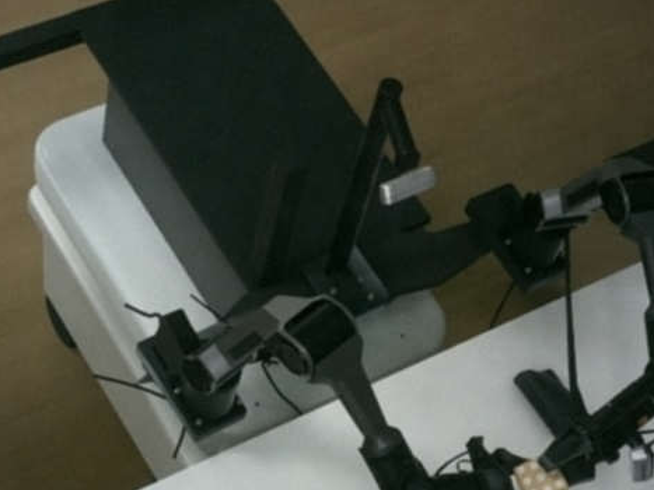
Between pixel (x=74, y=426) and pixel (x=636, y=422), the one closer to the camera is pixel (x=636, y=422).
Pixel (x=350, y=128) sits 3.08 metres from the camera.
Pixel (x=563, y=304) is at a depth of 2.97 metres.
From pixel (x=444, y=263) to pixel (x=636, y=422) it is 0.54 metres.
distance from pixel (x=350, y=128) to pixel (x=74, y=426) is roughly 0.89 metres
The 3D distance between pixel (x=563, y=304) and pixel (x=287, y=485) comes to 0.59 metres.
